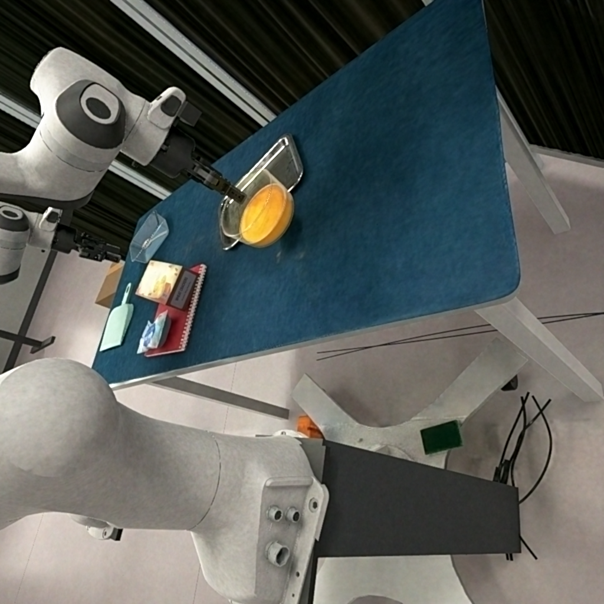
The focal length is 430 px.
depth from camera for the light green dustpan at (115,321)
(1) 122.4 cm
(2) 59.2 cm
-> 1
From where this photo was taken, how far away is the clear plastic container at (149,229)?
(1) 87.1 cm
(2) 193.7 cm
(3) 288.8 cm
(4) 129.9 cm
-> 4
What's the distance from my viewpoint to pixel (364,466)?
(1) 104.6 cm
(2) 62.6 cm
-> 2
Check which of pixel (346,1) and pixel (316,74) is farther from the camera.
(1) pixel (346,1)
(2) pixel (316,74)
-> 2
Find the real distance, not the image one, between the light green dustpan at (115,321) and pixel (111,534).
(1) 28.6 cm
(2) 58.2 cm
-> 2
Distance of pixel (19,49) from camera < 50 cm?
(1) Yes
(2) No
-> 2
